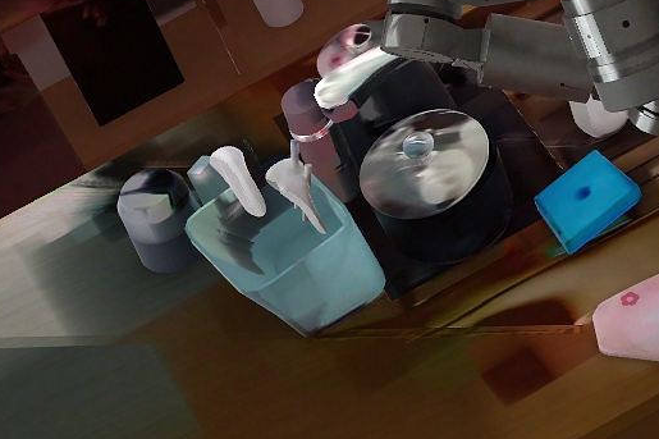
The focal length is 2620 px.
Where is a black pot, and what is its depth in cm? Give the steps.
Pixel: (401, 174)
Opposite edges: (363, 195), (486, 133)
Apparent size = sqrt((486 - 363)^2 + (195 - 133)^2) = 138 px
Real size ≈ 15.5 cm
Depth = focal length * real size / apparent size = 2620 * 15.5 / 138 = 294.3 cm
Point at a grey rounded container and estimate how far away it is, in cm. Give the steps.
Pixel: (156, 242)
Opposite edges: (141, 171), (186, 267)
Apparent size = sqrt((186 - 141)^2 + (267 - 171)^2) = 106 px
Real size ≈ 12.3 cm
Depth = focal length * real size / apparent size = 2620 * 12.3 / 106 = 304.0 cm
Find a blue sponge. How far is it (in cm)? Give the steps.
Pixel: (580, 218)
Opposite edges: (550, 228), (621, 171)
Apparent size = sqrt((621 - 550)^2 + (228 - 171)^2) = 91 px
Real size ≈ 10.2 cm
Depth = focal length * real size / apparent size = 2620 * 10.2 / 91 = 293.7 cm
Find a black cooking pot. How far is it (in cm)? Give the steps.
Pixel: (448, 227)
Opposite edges: (399, 251), (505, 170)
Apparent size = sqrt((505 - 399)^2 + (251 - 170)^2) = 133 px
Real size ≈ 15.2 cm
Depth = focal length * real size / apparent size = 2620 * 15.2 / 133 = 299.4 cm
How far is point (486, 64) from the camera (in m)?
2.53
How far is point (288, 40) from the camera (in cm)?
429.4
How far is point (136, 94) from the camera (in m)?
4.27
